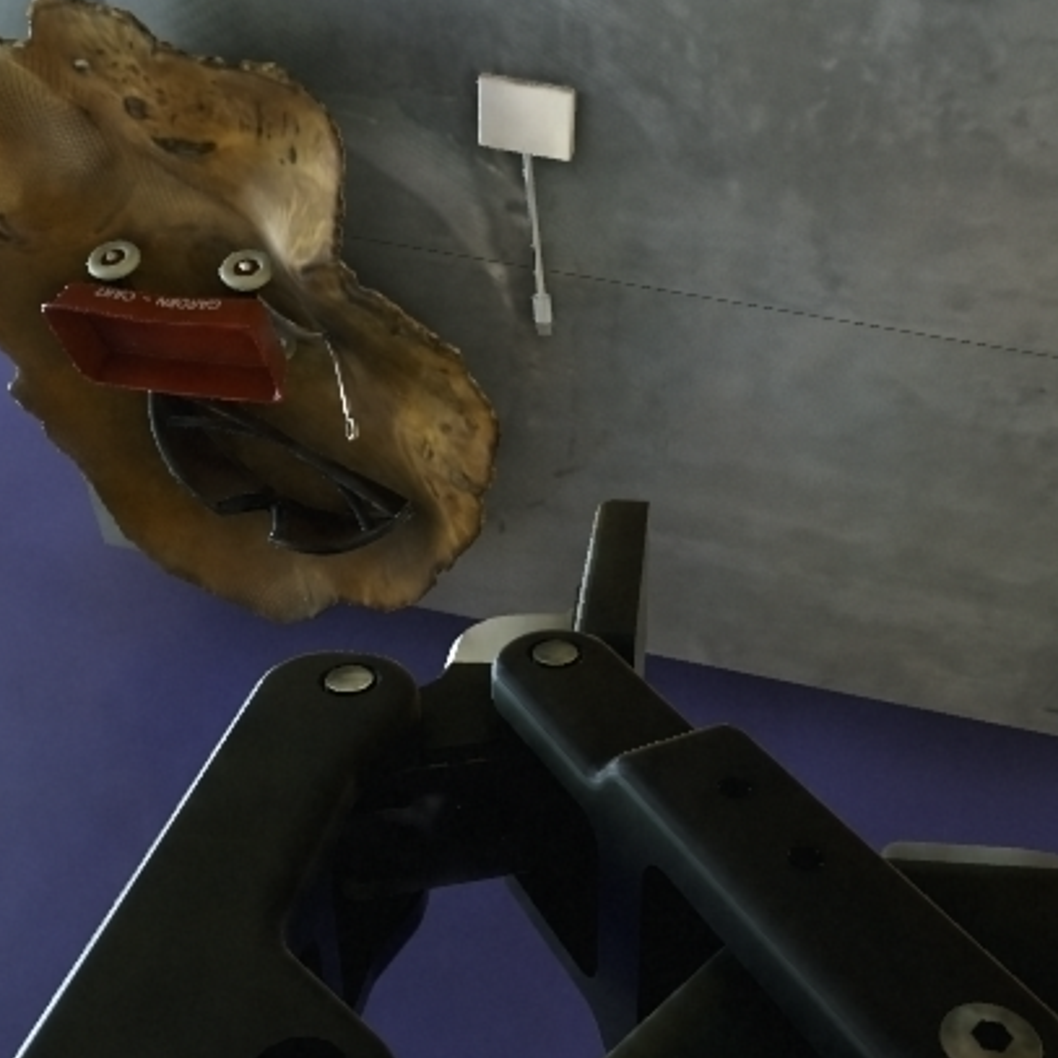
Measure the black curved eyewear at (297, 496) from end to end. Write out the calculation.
Real span ≈ 12.2 cm
Edge pixels: (150, 417), (377, 540)
Span in the image = sqrt((377 - 150)^2 + (540 - 417)^2) = 258 px
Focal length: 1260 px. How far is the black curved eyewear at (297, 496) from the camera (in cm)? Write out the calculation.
Depth = focal length * real span / span in the image = 1260 * 12.2 / 258 = 59.6 cm
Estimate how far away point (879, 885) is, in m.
0.084
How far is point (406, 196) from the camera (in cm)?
53.0
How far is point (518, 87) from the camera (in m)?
0.482
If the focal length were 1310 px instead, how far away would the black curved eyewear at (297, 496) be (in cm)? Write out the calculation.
Depth = focal length * real span / span in the image = 1310 * 12.2 / 258 = 61.9 cm
